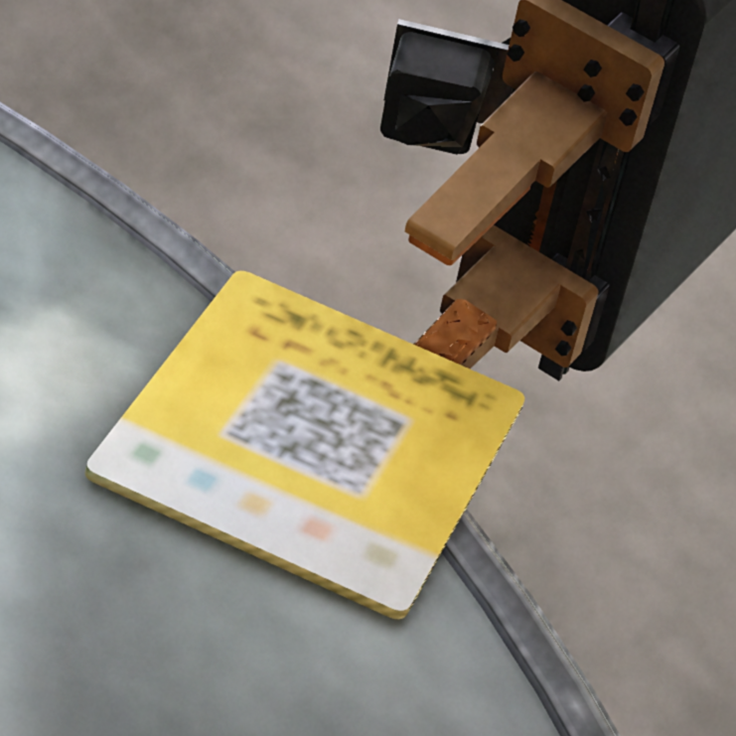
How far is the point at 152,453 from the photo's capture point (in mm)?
551

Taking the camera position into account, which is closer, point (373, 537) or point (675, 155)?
point (373, 537)

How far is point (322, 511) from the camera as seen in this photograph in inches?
21.66

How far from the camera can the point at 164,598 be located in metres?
0.52

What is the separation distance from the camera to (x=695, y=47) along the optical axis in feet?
1.92

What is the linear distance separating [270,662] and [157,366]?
91mm

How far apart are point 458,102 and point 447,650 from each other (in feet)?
0.53

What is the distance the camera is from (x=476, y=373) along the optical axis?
0.60 meters

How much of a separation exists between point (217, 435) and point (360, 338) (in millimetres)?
54

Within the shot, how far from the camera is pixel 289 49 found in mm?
1985

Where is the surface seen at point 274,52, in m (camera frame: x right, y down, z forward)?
(-0.074, -0.251, 1.977)

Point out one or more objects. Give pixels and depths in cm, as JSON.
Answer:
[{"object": "yellow qr code card", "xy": [360, 407], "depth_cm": 57.9}]

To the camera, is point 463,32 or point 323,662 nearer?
point 323,662

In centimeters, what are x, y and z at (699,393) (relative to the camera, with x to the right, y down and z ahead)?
(23.9, 1.9, 178.3)

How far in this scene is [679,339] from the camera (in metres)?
1.82

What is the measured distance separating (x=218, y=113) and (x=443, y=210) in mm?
1342

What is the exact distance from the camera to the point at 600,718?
52.7cm

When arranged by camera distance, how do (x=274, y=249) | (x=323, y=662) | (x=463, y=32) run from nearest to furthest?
(x=323, y=662), (x=274, y=249), (x=463, y=32)
